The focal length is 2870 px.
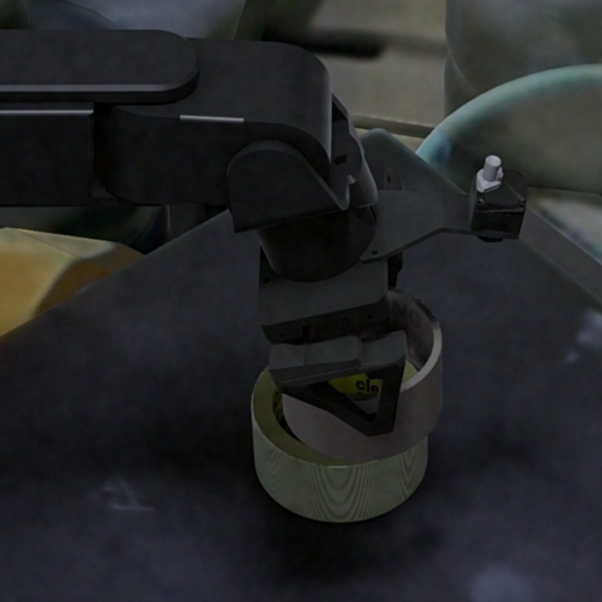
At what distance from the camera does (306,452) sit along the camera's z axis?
160.2 cm

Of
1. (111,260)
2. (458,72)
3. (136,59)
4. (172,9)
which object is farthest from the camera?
(172,9)

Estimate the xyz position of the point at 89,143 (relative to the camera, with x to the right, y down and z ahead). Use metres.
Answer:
(-0.099, -0.074, 1.348)

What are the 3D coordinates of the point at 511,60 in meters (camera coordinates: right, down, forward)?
(0.170, -0.195, 2.335)

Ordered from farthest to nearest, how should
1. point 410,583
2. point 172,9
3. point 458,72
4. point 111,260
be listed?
point 172,9, point 458,72, point 111,260, point 410,583

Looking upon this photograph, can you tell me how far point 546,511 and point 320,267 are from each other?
0.291 m

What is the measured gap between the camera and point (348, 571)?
160.4 cm

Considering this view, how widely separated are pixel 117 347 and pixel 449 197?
36.6 cm

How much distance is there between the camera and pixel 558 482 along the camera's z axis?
1.646 metres

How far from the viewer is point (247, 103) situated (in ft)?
4.422

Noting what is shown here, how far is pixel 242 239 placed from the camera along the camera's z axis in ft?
5.883

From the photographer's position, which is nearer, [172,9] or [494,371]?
[494,371]

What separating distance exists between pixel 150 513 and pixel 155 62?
373 millimetres

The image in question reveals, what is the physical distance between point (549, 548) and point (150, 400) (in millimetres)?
257

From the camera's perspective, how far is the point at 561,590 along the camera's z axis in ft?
5.218

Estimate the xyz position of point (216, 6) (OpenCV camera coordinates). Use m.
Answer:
(-0.078, -0.272, 2.660)

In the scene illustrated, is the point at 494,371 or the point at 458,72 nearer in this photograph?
the point at 494,371

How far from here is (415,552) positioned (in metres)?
1.613

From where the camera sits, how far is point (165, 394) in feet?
5.585

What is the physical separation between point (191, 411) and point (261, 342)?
0.224ft

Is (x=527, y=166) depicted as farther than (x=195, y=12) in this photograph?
No

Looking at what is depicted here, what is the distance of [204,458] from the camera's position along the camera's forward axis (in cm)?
166.6

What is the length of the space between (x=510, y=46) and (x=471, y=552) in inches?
31.43
